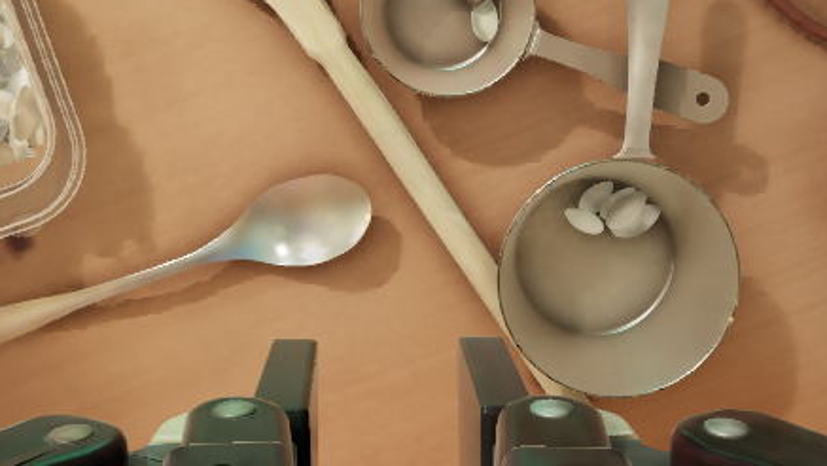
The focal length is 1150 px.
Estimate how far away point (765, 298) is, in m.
0.439
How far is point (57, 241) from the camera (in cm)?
43.7
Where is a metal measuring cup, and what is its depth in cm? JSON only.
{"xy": [686, 286], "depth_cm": 42.6}
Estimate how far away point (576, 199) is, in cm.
43.4
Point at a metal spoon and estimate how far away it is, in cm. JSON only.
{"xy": [275, 237], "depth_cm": 43.5}
